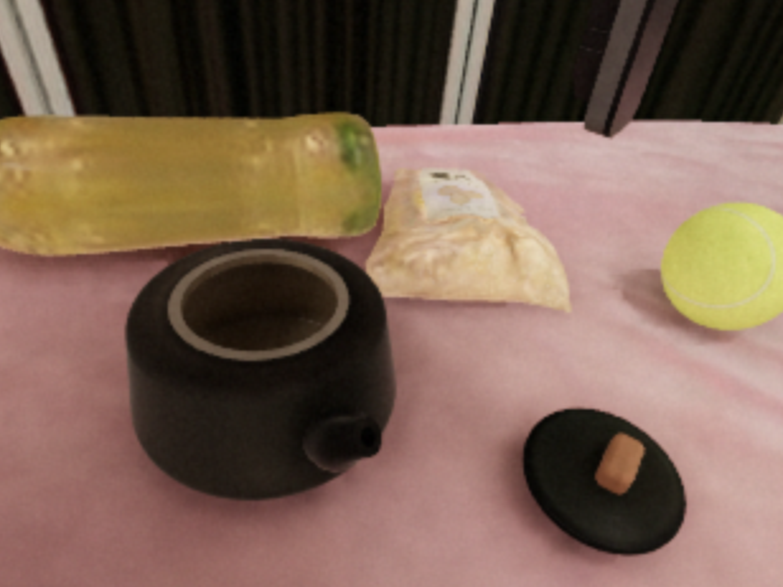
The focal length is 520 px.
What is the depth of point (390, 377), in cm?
19.4
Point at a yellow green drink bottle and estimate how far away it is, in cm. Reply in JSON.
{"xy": [214, 174], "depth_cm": 24.5}
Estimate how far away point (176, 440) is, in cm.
16.0
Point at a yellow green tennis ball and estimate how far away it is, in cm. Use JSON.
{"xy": [753, 252], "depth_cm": 24.3}
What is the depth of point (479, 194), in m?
0.312
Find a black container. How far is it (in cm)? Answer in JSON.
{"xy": [306, 382], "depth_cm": 15.5}
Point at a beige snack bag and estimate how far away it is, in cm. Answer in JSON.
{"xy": [451, 255], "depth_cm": 26.8}
